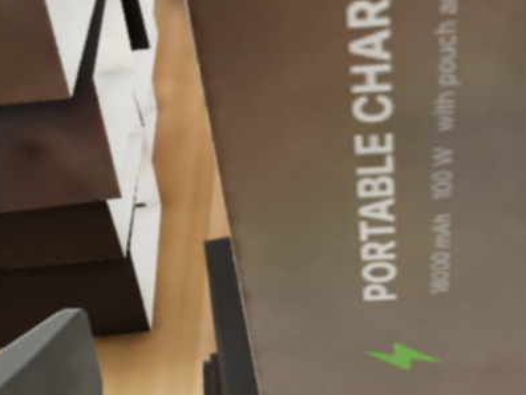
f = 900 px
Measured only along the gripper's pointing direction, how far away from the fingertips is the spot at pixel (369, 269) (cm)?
4.7 centimetres

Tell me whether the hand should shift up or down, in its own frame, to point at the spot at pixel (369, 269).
down

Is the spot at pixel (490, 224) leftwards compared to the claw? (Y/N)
N

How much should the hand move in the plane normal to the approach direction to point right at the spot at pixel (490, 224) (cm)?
right by 1.9 centimetres / down by 1.4 centimetres

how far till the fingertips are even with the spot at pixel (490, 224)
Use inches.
1.8 inches

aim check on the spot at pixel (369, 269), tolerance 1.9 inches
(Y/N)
Y

